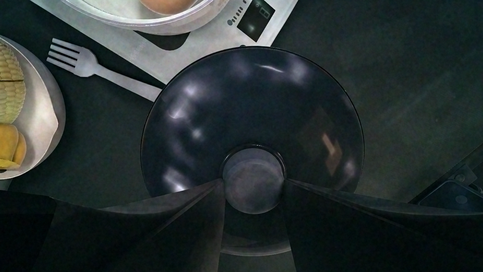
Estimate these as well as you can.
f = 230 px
sideways alignment to the utensil at (87,57): left by 0.13 metres
